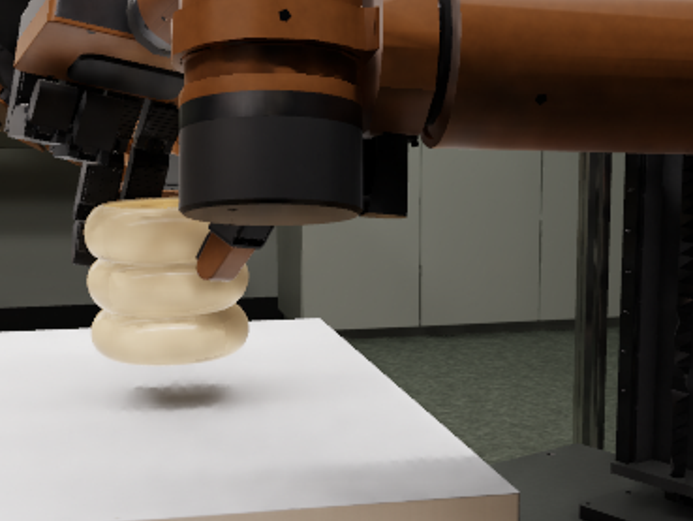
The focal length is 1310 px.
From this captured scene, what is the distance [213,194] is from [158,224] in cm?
27.6

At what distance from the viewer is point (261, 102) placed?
51.8 cm

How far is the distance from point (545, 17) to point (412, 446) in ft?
0.95

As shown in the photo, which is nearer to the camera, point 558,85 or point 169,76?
point 558,85

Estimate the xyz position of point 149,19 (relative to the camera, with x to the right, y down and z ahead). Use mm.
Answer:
(-100, -122, 665)

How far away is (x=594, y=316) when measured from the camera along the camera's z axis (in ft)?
6.93

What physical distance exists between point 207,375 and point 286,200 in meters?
0.42

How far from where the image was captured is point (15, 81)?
81.5 cm

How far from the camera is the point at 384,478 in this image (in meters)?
0.68

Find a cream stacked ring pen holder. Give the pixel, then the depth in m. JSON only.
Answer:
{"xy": [143, 283], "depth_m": 0.794}

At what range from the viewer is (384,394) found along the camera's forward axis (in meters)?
0.86

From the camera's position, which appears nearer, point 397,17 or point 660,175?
point 397,17

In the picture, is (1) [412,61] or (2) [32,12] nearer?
(1) [412,61]

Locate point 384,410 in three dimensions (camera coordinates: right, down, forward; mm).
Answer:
(23, 94, 821)

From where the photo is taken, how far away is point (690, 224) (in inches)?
49.43

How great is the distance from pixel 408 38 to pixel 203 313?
32.8 cm

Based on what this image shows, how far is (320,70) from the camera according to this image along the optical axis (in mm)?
528

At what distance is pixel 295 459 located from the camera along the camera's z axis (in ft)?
2.35
